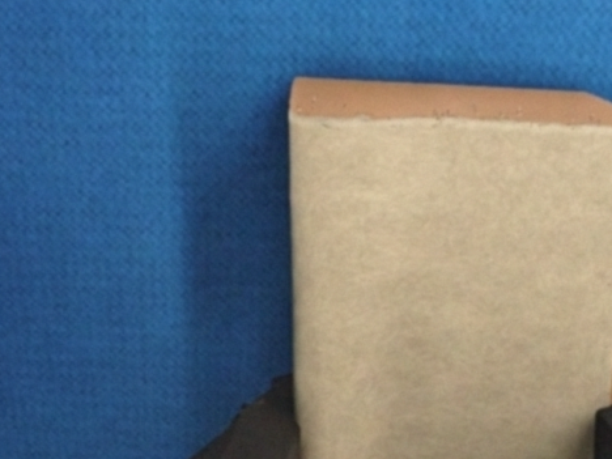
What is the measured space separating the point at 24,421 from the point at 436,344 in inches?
4.18

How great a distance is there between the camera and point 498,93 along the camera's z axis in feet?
0.42

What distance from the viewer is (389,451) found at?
0.411 ft

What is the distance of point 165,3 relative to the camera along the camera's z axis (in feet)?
0.44

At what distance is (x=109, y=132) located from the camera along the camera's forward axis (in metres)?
0.14

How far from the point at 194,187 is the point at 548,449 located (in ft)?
0.28

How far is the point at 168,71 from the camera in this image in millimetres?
139

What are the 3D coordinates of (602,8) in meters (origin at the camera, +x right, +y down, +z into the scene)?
(0.055, -0.041, 0.126)

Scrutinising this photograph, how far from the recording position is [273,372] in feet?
0.53

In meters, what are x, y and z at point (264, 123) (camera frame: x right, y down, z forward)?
(-0.008, -0.021, 0.141)

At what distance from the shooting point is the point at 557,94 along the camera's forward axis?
129 millimetres

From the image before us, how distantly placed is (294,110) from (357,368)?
0.04 m

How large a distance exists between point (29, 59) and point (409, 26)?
7.4 centimetres

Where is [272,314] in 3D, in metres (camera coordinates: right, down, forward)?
(-0.007, 0.019, 0.156)

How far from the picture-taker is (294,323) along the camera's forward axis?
0.12m

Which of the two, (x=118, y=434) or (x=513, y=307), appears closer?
(x=513, y=307)

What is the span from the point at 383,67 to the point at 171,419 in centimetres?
9.5

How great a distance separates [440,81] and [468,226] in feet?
0.12

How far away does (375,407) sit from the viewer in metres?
0.12
